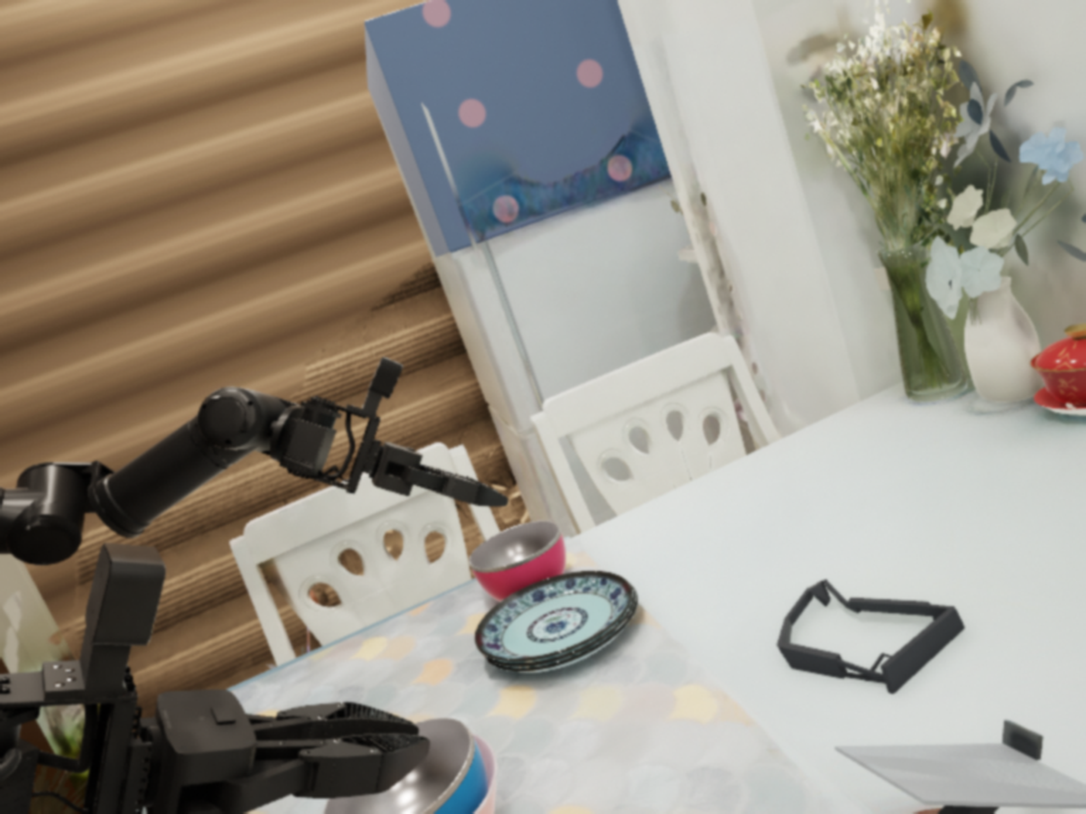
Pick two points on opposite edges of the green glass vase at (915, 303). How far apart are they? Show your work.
Physical size ≈ 22.3 cm
Edges: (901, 248), (939, 399)
Size in the image = √((939 − 901)² + (399 − 248)²) = 156 px
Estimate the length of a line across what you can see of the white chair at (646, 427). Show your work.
Physical size ≈ 37.9 cm
Edges: (551, 471), (753, 380)
Size in the image = √((753 − 551)² + (471 − 380)²) = 222 px
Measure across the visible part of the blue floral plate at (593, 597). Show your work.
Physical size ≈ 17.9 cm
Edges: (476, 647), (630, 586)
Size in the image = √((630 − 476)² + (647 − 586)²) = 166 px
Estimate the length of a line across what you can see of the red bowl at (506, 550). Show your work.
Physical size ≈ 12.0 cm
Edges: (475, 577), (564, 538)
Size in the image = √((564 − 475)² + (577 − 538)²) = 97 px
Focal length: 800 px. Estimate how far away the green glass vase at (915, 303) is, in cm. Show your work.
Distance = focal length × physical size ÷ size in the image = 800 × 22.3 ÷ 156 = 114.4 cm
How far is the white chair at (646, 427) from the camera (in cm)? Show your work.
Distance = focal length × physical size ÷ size in the image = 800 × 37.9 ÷ 222 = 136.6 cm
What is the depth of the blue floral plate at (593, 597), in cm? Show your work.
Distance = focal length × physical size ÷ size in the image = 800 × 17.9 ÷ 166 = 86.3 cm
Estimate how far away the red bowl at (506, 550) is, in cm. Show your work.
Distance = focal length × physical size ÷ size in the image = 800 × 12.0 ÷ 97 = 99.0 cm
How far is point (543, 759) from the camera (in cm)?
68.8
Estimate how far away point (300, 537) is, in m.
1.20
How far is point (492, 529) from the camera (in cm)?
124.7
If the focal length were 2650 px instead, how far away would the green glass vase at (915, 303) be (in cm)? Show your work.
Distance = focal length × physical size ÷ size in the image = 2650 × 22.3 ÷ 156 = 378.8 cm
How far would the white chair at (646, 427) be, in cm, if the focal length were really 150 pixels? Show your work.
Distance = focal length × physical size ÷ size in the image = 150 × 37.9 ÷ 222 = 25.6 cm
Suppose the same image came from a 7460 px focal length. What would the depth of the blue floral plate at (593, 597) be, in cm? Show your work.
Distance = focal length × physical size ÷ size in the image = 7460 × 17.9 ÷ 166 = 804.4 cm
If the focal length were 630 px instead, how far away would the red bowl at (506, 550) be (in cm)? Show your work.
Distance = focal length × physical size ÷ size in the image = 630 × 12.0 ÷ 97 = 77.9 cm
